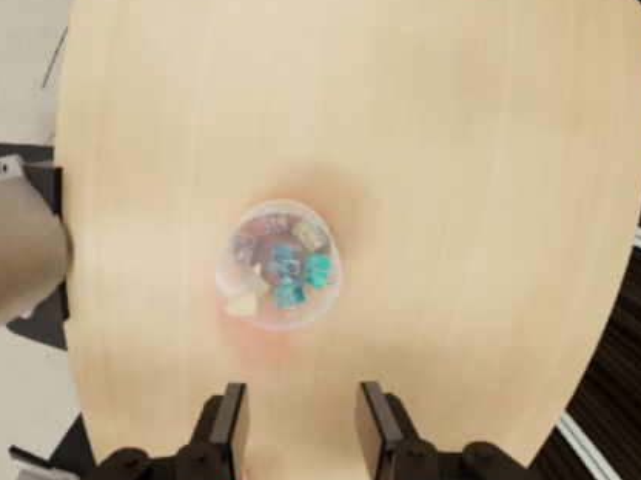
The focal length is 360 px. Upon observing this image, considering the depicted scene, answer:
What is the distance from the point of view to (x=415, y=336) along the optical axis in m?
0.366

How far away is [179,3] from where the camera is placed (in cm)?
25.7

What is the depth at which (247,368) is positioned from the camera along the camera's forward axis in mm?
363

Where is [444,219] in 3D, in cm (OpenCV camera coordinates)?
(11.8, -1.9, 33.2)

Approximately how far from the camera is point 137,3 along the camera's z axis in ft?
0.825

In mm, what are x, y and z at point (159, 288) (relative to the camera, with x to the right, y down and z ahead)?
(-158, 49, 331)

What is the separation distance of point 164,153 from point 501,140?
12.50 inches

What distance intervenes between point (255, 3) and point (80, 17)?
17.5 centimetres

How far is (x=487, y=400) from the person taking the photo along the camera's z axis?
40.7 cm

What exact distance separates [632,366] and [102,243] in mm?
1161

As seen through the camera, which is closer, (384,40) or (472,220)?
(384,40)

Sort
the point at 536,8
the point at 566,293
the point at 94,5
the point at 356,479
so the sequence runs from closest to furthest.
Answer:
the point at 94,5 → the point at 536,8 → the point at 566,293 → the point at 356,479

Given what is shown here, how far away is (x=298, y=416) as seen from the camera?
38.7cm

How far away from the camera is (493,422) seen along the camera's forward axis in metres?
0.422

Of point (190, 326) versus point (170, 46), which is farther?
point (190, 326)

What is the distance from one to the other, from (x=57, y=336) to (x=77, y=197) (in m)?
0.868

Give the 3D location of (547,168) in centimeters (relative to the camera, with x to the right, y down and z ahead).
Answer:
(24.1, -7.2, 32.6)

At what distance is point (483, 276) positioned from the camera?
1.157 ft

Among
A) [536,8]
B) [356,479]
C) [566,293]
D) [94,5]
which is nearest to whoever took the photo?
[94,5]

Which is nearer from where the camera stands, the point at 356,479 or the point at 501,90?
the point at 501,90

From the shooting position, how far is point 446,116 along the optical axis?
0.304 meters

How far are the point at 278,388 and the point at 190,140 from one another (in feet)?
0.890

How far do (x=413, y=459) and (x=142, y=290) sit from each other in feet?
1.050
